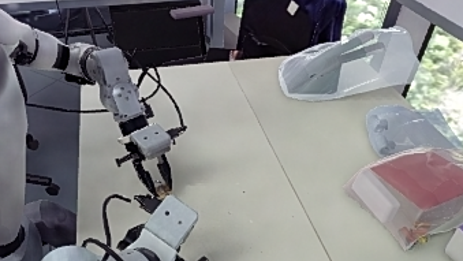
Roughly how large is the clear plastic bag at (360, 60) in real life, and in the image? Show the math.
True size ~ 33.0 cm
Endpoints: (278, 75), (413, 52)
Apparent size = sqrt((413 - 278)**2 + (75 - 52)**2) = 137 px
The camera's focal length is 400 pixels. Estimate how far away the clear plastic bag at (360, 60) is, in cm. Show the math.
Distance from the camera = focal length * true size / apparent size = 400 * 33.0 / 137 = 96.4 cm
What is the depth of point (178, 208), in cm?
48.8
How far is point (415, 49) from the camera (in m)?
1.535
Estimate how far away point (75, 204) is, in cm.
174.6
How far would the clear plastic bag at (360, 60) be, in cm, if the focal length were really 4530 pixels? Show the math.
Distance from the camera = focal length * true size / apparent size = 4530 * 33.0 / 137 = 1091.2 cm
